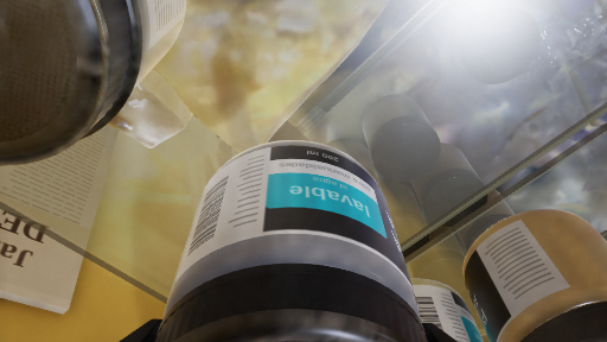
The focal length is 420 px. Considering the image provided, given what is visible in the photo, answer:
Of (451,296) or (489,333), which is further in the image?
(451,296)

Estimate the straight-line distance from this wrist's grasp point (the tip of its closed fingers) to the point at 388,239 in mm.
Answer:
37

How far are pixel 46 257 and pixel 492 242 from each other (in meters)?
0.226

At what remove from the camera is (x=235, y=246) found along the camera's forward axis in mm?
96

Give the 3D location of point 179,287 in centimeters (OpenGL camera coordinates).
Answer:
(-3.0, -2.8, -10.0)

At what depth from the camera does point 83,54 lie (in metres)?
0.089

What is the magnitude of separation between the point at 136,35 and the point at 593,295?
179 mm

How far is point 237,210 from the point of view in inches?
4.25

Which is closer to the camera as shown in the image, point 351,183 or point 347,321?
point 347,321

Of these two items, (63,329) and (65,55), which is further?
(63,329)

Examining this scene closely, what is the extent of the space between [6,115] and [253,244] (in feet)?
0.208

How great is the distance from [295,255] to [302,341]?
0.76 inches

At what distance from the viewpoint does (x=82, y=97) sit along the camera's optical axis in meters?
0.094

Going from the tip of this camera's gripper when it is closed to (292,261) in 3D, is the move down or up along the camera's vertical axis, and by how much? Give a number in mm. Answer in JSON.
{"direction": "up", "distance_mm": 25}

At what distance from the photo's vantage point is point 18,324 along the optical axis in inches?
7.73

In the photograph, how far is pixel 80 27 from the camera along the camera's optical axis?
0.086 meters

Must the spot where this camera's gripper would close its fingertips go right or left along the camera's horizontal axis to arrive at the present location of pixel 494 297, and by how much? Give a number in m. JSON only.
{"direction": "right", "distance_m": 0.088}

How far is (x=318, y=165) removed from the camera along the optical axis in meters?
0.123

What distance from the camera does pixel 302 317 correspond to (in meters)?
0.078

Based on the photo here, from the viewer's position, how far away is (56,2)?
0.272 feet

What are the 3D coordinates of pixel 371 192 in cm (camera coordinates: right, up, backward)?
(2.1, -0.7, -12.7)

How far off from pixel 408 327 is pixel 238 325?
0.036m

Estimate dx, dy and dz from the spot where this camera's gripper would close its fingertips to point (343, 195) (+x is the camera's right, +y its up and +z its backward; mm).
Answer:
(14, 38, -2)

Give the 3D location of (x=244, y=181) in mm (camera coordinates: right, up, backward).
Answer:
(-17, -3, -119)

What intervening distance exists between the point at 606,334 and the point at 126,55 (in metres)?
0.175

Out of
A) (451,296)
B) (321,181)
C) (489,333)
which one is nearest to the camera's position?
(321,181)

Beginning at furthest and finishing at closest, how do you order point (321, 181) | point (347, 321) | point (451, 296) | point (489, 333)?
point (451, 296) > point (489, 333) > point (321, 181) > point (347, 321)
